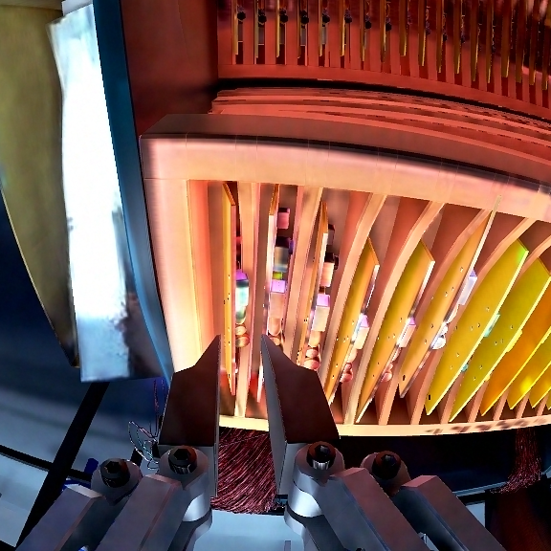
left/right + up/down from the gripper's centerline to pixel (332,302)
Use centimeters. Round it.
Answer:
Right: 4 cm / up: 1 cm
How far apart sideways are the gripper tips and pixel (425,297), and in what direction in centimeters? Round it.
Answer:
Right: 8 cm
From the hand camera, give pixel (364,81)'s vertical offset from the gripper centerline. Use centimeters. Round it.
Answer:
Up: 13 cm
Can you tell me the distance from the gripper's fingers to the circuit board located at (233,338) in centimeters? Round it.
Answer:
2 cm
How far forward of the tool tip is pixel (364,81), along the tool axis in centimeters? Round it.
Answer:
18 cm
What side-to-side motion aligns the claw with pixel (364,81) in centimeters? Round it.
Answer:
Right: 11 cm
